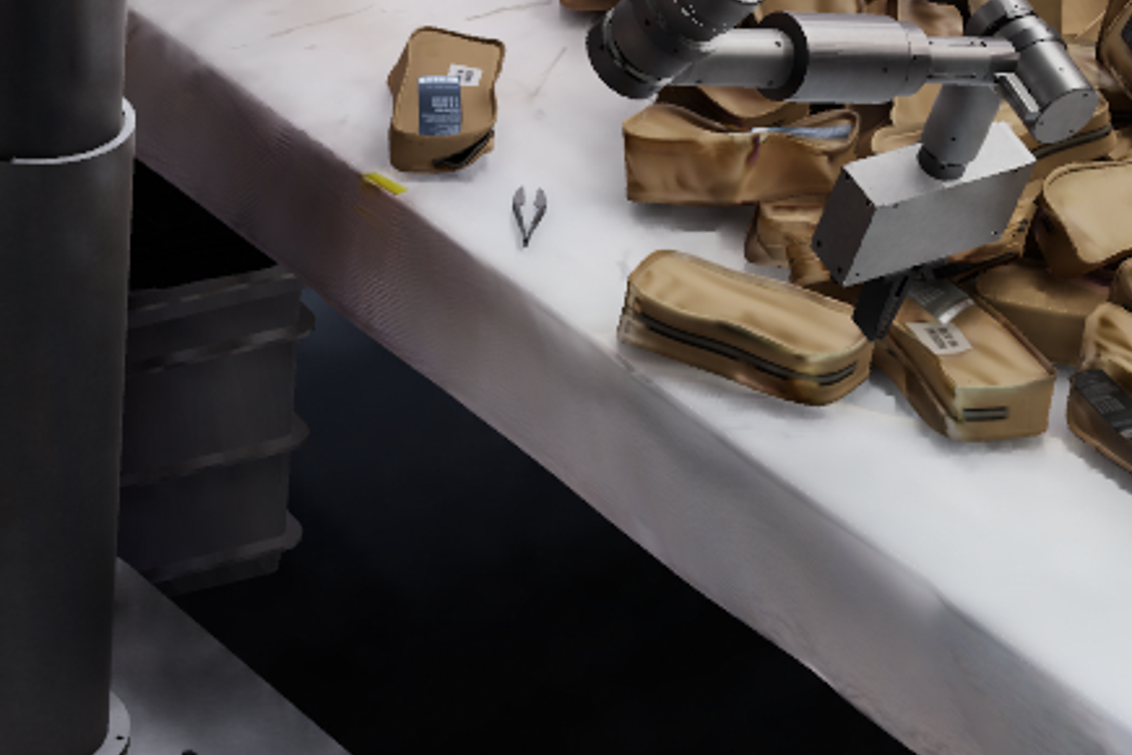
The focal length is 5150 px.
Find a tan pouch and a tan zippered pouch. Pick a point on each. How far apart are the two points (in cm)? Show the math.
Tan pouch: pixel (781, 324), depth ≈ 385.3 cm
Tan zippered pouch: pixel (461, 102), depth ≈ 413.8 cm
Difference across the image ≈ 31.2 cm
Depth difference = 413.8 - 385.3 = 28.5 cm
Distance = √(difference across the image² + depth difference²) = √(31.2² + 28.5²) = 42.3 cm
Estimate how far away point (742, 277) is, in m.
3.916
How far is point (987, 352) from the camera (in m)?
3.848
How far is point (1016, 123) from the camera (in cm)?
401.1
